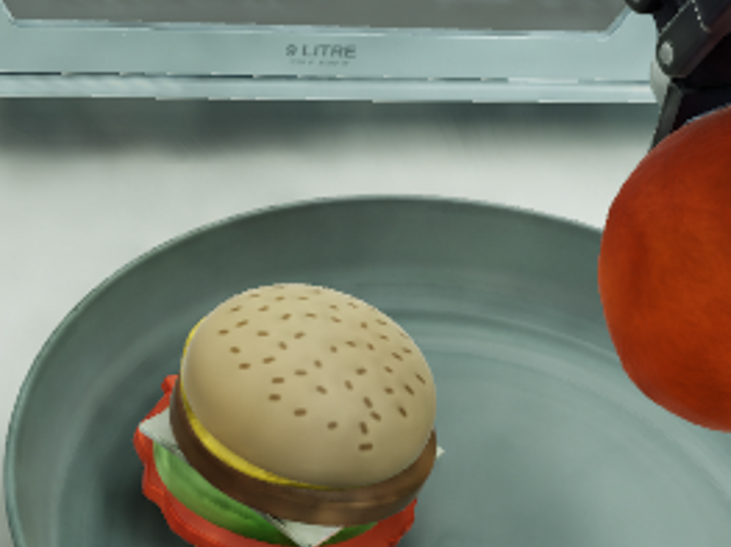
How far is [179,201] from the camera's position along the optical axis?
64.2cm

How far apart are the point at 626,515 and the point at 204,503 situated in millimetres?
128

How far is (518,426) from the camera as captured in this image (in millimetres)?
565

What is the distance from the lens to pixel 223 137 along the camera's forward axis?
67.6 cm

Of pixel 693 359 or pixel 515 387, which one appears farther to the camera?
pixel 515 387

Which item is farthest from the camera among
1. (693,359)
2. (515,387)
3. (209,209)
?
(209,209)

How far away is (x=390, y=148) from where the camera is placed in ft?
2.248

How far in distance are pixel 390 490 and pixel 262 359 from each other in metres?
0.048

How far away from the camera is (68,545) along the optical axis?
49.9 centimetres

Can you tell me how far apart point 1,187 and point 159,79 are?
0.064 m

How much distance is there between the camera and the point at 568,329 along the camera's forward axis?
1.975 feet

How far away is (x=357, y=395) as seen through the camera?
18.80 inches

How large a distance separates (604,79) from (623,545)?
20.2cm

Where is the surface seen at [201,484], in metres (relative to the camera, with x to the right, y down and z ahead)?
(-0.043, 0.055, 0.492)

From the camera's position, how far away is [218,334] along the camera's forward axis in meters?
0.486

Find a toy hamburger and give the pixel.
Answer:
(282, 415)

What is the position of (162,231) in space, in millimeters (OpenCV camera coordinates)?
(-67, -14, 627)
